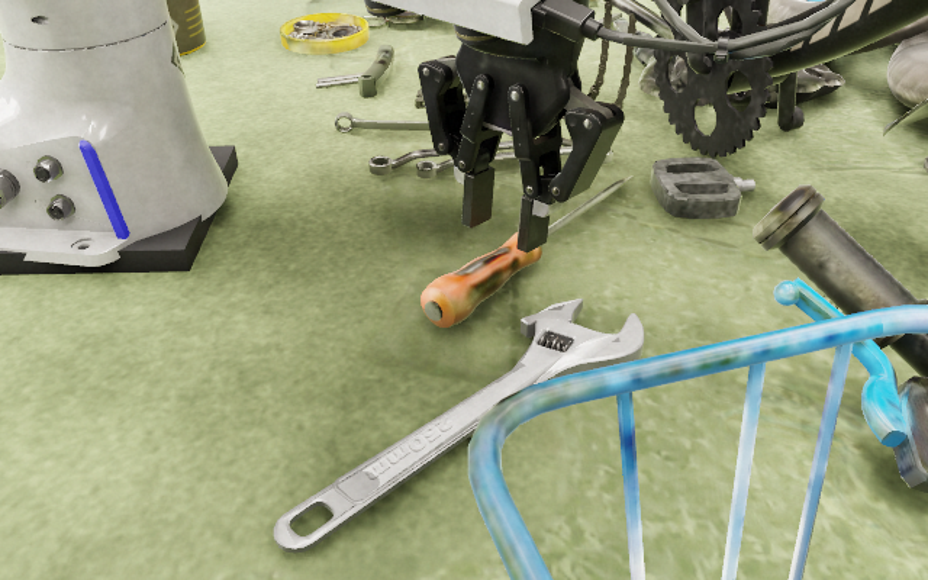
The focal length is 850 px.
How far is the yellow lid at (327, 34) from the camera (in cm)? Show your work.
True size ≈ 10.1 cm
Edges: (280, 34), (367, 34)
Size in the image = 367 − 280 = 87 px
Depth = focal length × true size ÷ size in the image = 850 × 10.1 ÷ 87 = 98.7 cm
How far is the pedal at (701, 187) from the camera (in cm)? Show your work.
True size ≈ 8.2 cm
Edges: (651, 187), (755, 187)
Size in the image = 755 − 651 = 104 px
Depth = focal length × true size ÷ size in the image = 850 × 8.2 ÷ 104 = 67.0 cm
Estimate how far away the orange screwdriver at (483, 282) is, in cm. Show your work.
True size ≈ 2.7 cm
Edges: (468, 262), (493, 294)
Size in the image = √((493 − 468)² + (294 − 262)²) = 41 px
Depth = focal length × true size ÷ size in the image = 850 × 2.7 ÷ 41 = 56.0 cm
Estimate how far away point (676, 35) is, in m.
0.74
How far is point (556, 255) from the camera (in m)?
0.62
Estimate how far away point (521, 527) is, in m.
0.22
